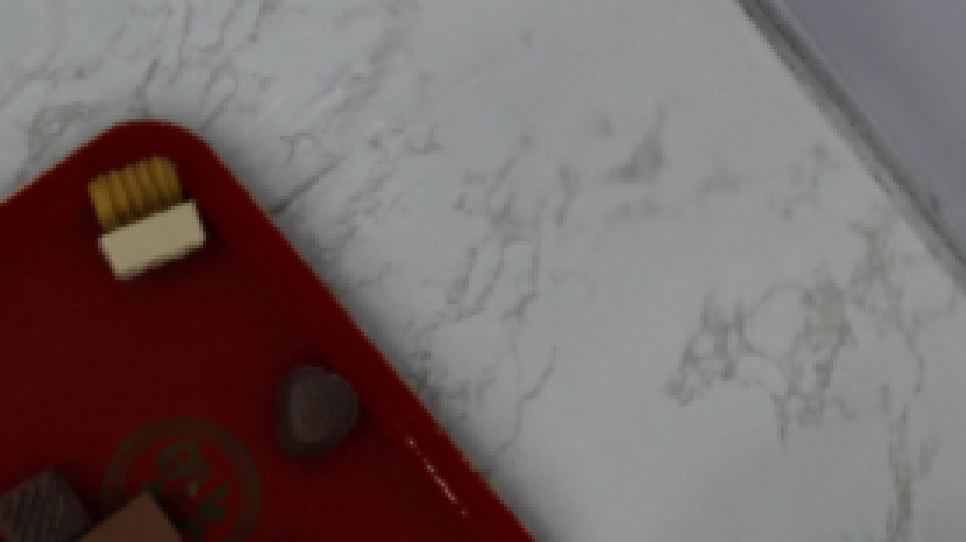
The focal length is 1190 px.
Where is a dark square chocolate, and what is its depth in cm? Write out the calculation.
Pixel: (29, 512)
Endpoints: (3, 541), (76, 497)
Span in the image = √((76 − 3)² + (541 − 497)²) = 85 px
True span ≈ 2.7 cm
Depth = focal length × true span ÷ span in the image = 1190 × 2.7 ÷ 85 = 37.8 cm
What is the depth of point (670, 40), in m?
0.509
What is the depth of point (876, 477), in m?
0.481
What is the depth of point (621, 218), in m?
0.486
